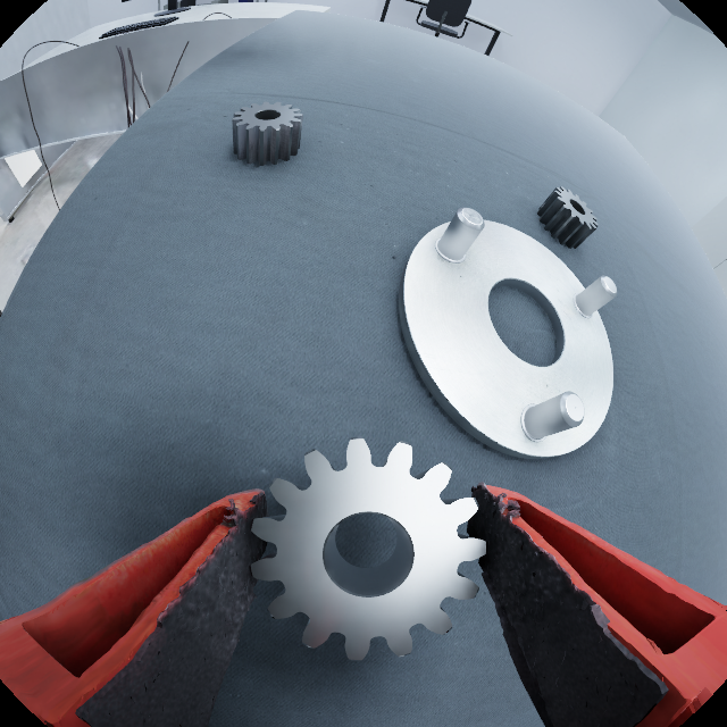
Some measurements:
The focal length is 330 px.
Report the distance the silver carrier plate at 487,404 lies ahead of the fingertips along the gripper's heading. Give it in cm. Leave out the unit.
6.4
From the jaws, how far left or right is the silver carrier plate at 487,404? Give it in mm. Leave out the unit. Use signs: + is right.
50
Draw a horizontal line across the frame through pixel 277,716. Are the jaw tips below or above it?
Above
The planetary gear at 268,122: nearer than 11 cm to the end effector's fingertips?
Nope
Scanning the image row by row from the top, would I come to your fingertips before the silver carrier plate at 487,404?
Nope
